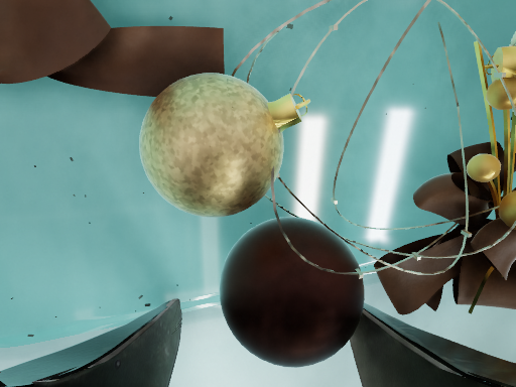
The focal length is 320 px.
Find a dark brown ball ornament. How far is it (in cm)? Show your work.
Location: (307, 316)
Endpoints: (225, 259), (346, 343)
Size in the image = sqrt((346 - 225)^2 + (343 - 259)^2) = 147 px
Physical size: about 4.4 cm
Distance = focal length * physical size / size in the image = 320 * 4.4 / 147 = 9.6 cm
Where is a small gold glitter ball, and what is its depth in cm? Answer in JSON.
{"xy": [183, 150], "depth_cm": 7.1}
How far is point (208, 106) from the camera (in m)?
0.072
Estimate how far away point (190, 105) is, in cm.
7.2
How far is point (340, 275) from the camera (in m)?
0.093
